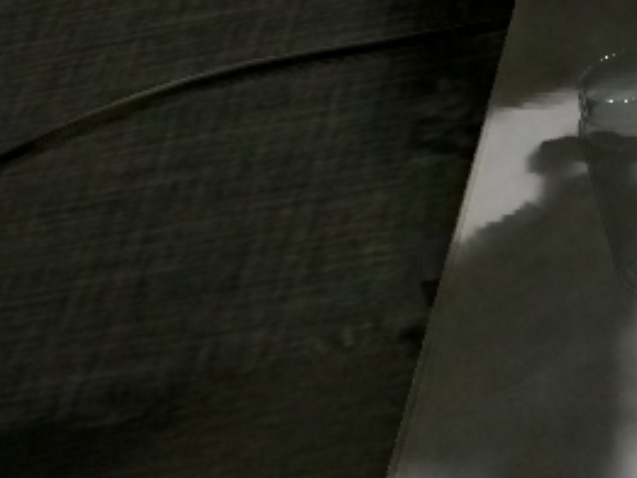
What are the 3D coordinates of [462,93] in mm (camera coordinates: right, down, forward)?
(131, -132, 3692)

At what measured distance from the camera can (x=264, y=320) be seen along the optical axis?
3439mm

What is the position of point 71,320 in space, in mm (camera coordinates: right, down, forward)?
(-214, 71, 3531)

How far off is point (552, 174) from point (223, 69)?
49.91 inches

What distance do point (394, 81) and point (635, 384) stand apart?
4.636 feet

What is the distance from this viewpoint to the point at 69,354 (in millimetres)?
3481

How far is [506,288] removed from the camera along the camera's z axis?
2493mm

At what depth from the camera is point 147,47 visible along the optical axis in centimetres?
395.4

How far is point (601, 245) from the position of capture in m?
2.51

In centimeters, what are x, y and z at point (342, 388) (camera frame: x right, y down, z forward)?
(2.0, 12.2, 331.0)

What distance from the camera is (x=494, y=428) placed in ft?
7.75

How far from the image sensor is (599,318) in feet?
7.99

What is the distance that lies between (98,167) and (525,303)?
133.9 centimetres

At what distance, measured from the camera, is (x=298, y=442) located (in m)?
3.26

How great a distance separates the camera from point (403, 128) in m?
3.67
